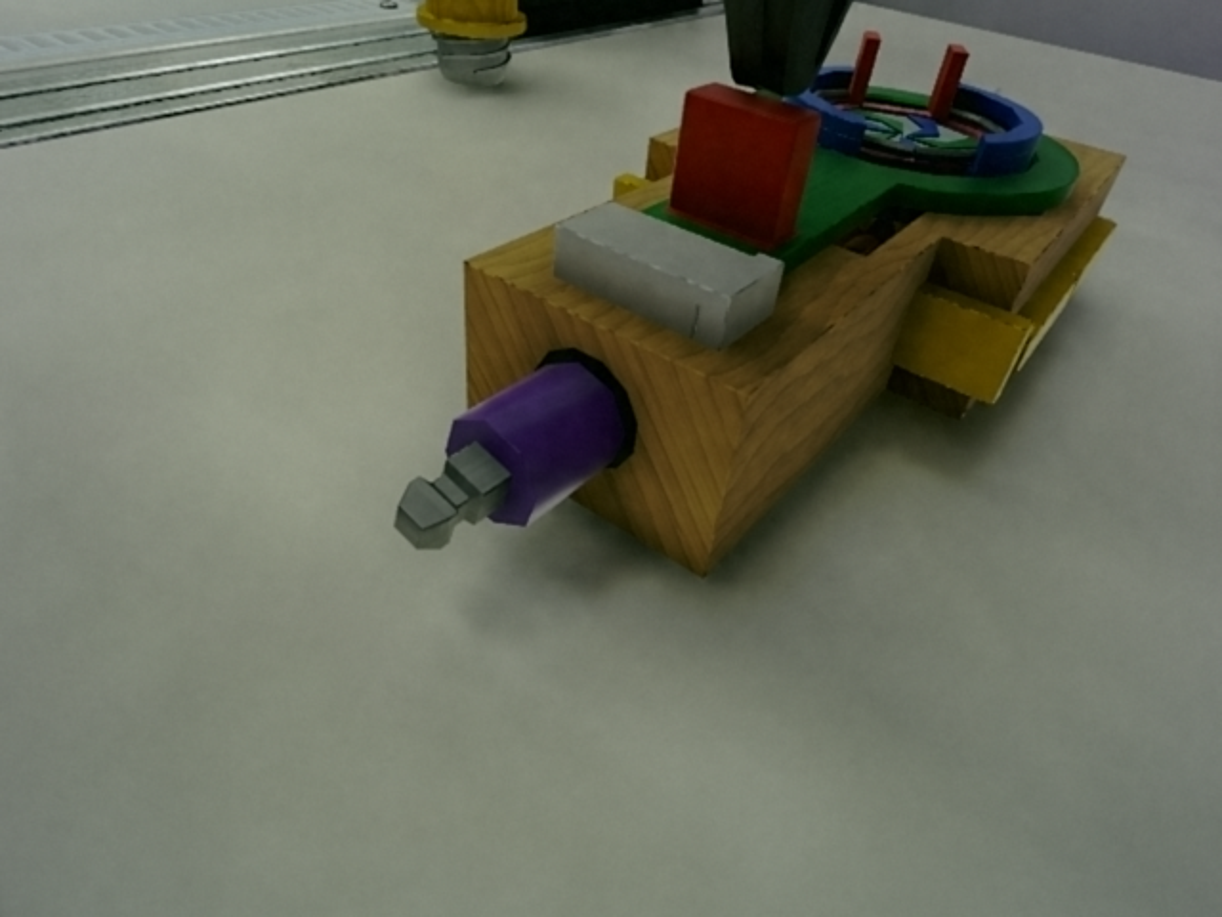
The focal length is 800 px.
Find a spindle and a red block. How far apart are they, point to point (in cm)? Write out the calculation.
Spindle: at (550, 417), depth ~ 11.8 cm
Red block: at (764, 172), depth ~ 13.2 cm
Offset across the image ~ 5.4 cm
Depth offset = 13.2 - 11.8 = 1.4 cm
Distance = sqrt(offset across the image**2 + depth offset**2) = sqrt(5.4**2 + 1.4**2) = 5.6 cm
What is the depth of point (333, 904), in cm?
9.2
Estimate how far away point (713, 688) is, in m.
0.119
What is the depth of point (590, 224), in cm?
12.9
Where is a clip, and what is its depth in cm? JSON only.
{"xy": [951, 56], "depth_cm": 20.4}
